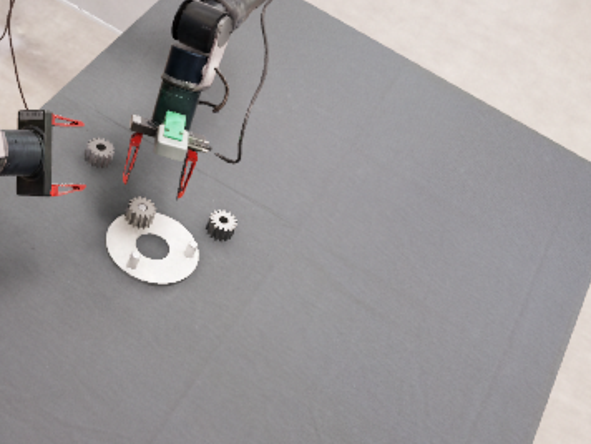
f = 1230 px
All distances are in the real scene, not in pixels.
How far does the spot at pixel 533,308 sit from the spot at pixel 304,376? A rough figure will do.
0.5m
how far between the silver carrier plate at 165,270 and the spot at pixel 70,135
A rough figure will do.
0.3m
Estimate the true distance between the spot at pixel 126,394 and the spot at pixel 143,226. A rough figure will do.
0.3m
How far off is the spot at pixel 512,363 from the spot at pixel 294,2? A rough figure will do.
0.8m
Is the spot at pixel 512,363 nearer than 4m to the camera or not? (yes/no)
yes
